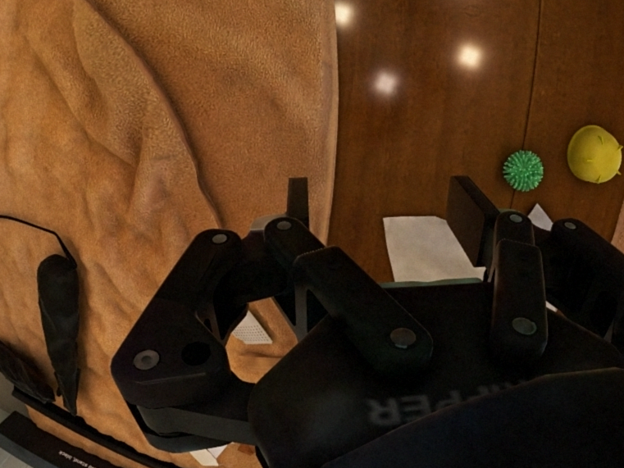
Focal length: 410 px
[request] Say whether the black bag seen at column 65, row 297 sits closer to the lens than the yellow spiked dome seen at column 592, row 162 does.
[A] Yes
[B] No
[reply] [B]
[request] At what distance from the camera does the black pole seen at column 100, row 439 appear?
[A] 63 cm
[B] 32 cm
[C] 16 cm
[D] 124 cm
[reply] [A]
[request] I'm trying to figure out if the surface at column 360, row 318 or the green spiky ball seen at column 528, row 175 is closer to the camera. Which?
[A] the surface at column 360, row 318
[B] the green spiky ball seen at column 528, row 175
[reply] [A]
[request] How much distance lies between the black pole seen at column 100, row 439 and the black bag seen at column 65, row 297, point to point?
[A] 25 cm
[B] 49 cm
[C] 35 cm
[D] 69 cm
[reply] [C]
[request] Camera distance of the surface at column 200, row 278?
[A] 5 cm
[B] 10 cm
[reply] [B]
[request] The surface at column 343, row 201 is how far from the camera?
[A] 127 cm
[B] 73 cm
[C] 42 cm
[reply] [C]
